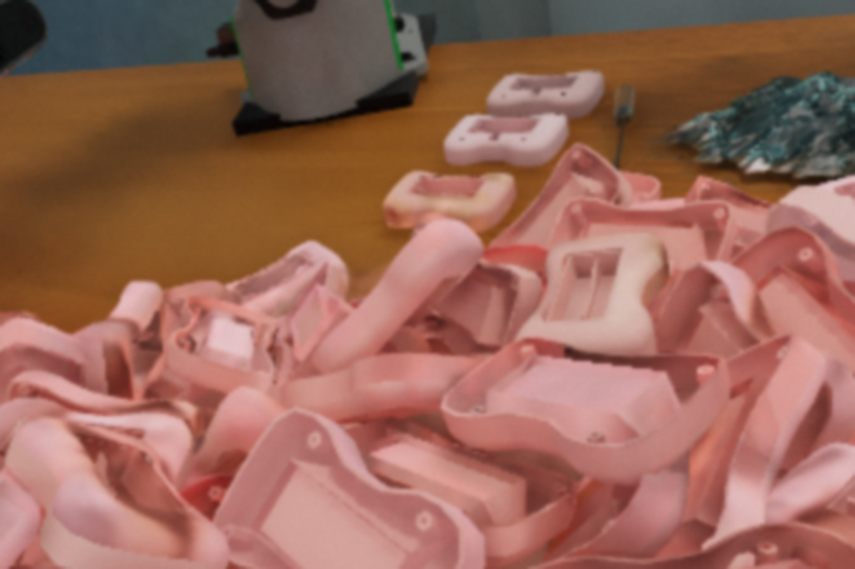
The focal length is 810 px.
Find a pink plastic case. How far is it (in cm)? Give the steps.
Pixel: (537, 146)
Edge pixels: (446, 139), (566, 139)
Span in pixels = 566 - 446 = 120 px
Actual span ≈ 8.6 cm
Distance = focal length · actual span / span in pixels = 810 · 8.6 / 120 = 58.0 cm
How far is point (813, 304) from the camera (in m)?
0.29
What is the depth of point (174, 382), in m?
0.44
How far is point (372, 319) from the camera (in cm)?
33.6
